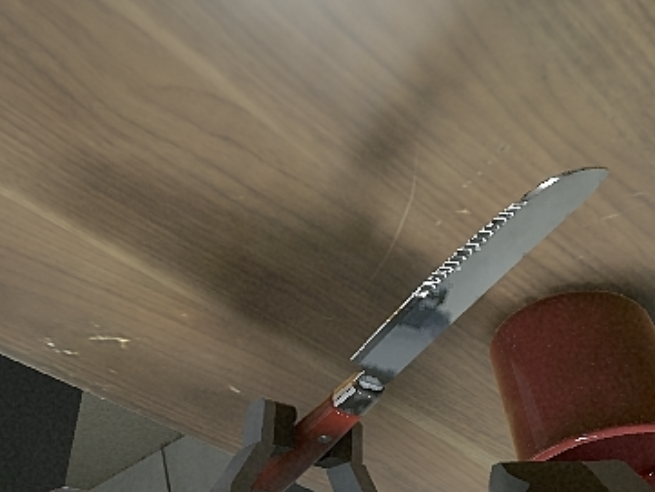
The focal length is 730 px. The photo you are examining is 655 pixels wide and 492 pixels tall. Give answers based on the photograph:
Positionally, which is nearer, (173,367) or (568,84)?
(568,84)

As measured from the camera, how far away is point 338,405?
26.6cm

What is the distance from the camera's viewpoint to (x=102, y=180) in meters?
0.302

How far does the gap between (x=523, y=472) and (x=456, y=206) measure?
24.9 centimetres

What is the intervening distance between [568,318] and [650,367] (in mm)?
39

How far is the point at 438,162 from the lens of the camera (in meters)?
0.308

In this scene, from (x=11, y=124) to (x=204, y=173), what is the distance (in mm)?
79

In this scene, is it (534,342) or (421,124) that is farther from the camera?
(534,342)

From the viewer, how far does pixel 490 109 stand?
0.289 m

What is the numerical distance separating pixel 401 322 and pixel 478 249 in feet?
0.126

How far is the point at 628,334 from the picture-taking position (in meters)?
0.356

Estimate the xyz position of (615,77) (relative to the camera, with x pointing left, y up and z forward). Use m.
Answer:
(-0.109, 0.064, 0.282)

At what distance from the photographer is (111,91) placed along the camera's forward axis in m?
0.269

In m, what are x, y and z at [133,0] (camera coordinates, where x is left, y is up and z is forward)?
(0.067, 0.085, 0.242)

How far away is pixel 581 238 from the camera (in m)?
0.349

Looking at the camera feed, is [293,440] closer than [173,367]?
Yes

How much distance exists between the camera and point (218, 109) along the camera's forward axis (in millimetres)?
279
